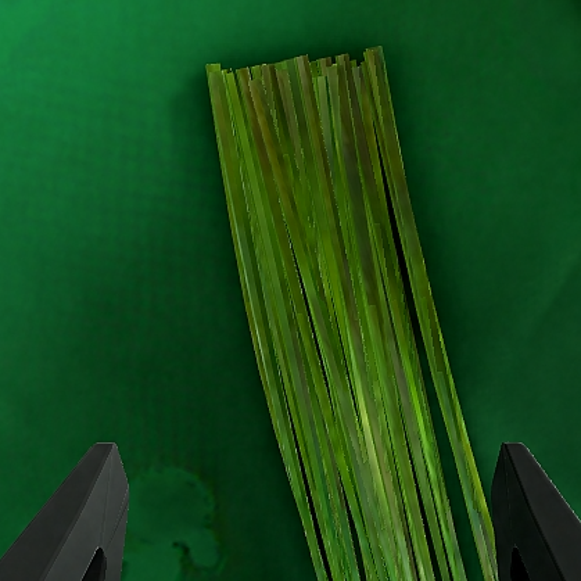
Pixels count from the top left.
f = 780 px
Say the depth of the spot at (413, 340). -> ~7.0 inches
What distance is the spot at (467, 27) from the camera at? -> ~6.3 inches
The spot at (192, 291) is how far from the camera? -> ~7.1 inches
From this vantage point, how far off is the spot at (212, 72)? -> ~6.2 inches
